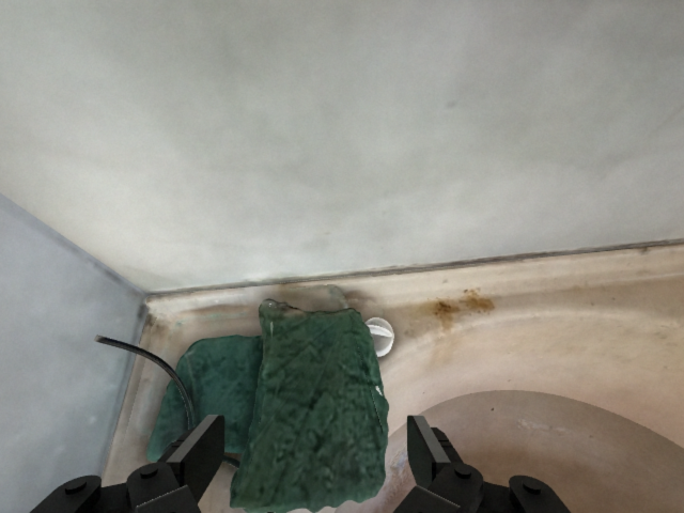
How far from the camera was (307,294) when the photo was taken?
229 mm

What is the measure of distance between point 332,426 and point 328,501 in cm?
3.2

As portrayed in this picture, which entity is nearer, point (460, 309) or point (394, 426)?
point (460, 309)

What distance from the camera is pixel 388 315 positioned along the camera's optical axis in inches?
9.16

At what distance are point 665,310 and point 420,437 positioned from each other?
0.767 ft

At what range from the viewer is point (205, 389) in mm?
191

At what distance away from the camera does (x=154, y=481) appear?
9.2 centimetres

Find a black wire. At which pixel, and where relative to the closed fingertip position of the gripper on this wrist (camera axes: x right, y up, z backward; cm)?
[126, 347], offset (-10.1, 3.6, -1.1)

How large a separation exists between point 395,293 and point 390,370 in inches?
2.23

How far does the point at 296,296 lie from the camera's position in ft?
0.751

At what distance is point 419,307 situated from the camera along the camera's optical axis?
235 mm

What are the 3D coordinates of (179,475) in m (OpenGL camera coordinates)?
(-0.056, -0.076, -0.102)

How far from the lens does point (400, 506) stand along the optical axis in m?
0.077

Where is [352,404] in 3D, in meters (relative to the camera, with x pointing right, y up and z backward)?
(0.006, -0.086, -0.172)

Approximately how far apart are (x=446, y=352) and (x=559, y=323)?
0.088 m

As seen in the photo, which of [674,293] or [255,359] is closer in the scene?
[255,359]

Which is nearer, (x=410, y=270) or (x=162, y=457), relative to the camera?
(x=162, y=457)

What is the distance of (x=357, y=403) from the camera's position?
6.80 inches

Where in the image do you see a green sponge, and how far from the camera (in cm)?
[337,447], 15.8 cm
